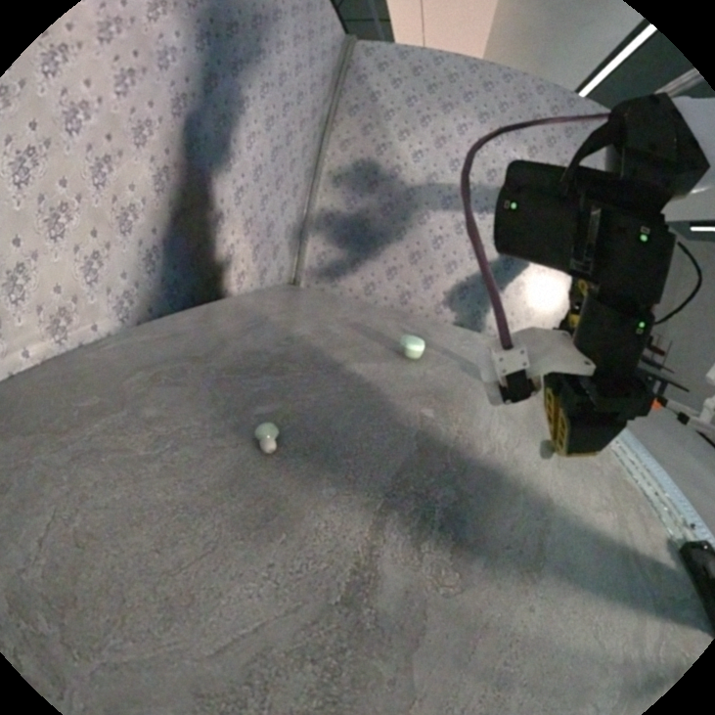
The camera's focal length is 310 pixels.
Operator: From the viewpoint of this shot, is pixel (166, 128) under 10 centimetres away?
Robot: no
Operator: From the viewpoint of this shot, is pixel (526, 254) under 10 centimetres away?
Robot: no
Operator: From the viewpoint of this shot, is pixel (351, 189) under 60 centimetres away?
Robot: no
